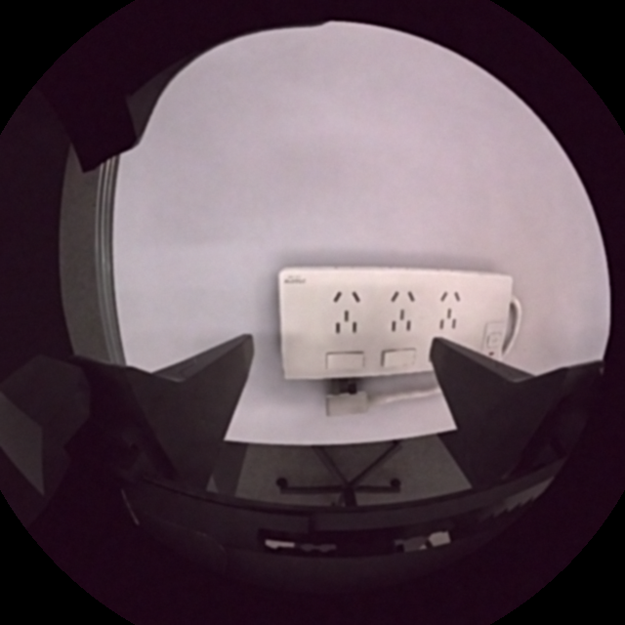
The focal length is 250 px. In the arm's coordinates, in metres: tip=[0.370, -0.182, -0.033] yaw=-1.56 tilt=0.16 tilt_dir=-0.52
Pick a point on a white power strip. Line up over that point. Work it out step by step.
White power strip: at (386, 327)
Spot straight below the gripper: (330, 314)
Offset right in the picture ~ 0.043 m
Offset up in the picture ~ -0.010 m
Picture right, in the arm's axes = (cos(yaw), sin(yaw)) = (cos(-1.56), sin(-1.56)) = (0.011, -1.000)
Picture up, in the arm's axes = (-sin(yaw), cos(yaw)) = (1.000, 0.011)
Move = offset right * picture right + offset up * picture up = 0.043 * (0.011, -1.000) + (-0.010) * (1.000, 0.011) = (-0.010, -0.043) m
Target = tip + move = (0.370, -0.182) + (-0.010, -0.043) = (0.360, -0.225) m
Distance to move = sqrt((-0.010)**2 + (-0.043)**2) = 0.044 m
Already lined up (within 0.02 m)? 0.044 >= 0.02, so no
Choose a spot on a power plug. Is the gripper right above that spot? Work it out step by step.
Power plug: at (333, 404)
Spot straight below the gripper: (330, 314)
Offset right in the picture ~ 0.004 m
Offset up in the picture ~ -0.072 m
Picture right, in the arm's axes = (cos(yaw), sin(yaw)) = (cos(-1.56), sin(-1.56)) = (0.011, -1.000)
Picture up, in the arm's axes = (-sin(yaw), cos(yaw)) = (1.000, 0.011)
Move = offset right * picture right + offset up * picture up = 0.004 * (0.011, -1.000) + (-0.072) * (1.000, 0.011) = (-0.072, -0.005) m
Target = tip + move = (0.370, -0.182) + (-0.072, -0.005) = (0.298, -0.187) m
Distance to move = sqrt((-0.072)**2 + (-0.005)**2) = 0.072 m
Lined up (within 0.02 m)? 0.072 >= 0.02, so no
